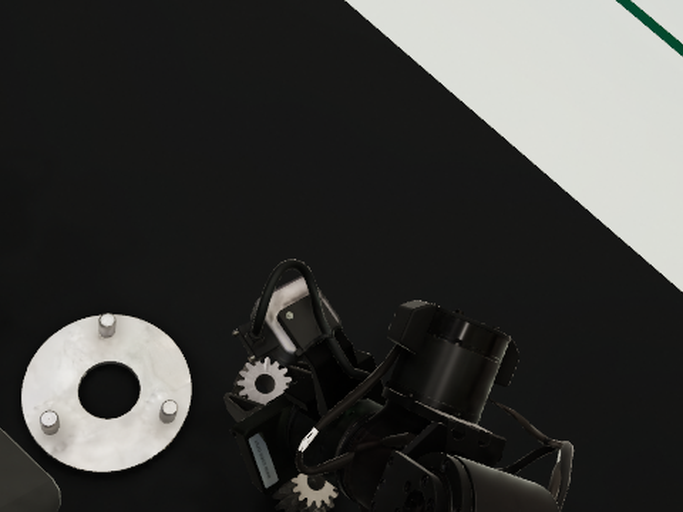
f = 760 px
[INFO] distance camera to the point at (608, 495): 74 centimetres
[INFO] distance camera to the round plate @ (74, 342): 66 centimetres
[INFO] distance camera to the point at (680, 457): 79 centimetres
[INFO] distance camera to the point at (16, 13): 80 centimetres
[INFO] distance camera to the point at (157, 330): 68 centimetres
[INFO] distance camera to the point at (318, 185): 81 centimetres
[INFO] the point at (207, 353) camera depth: 70 centimetres
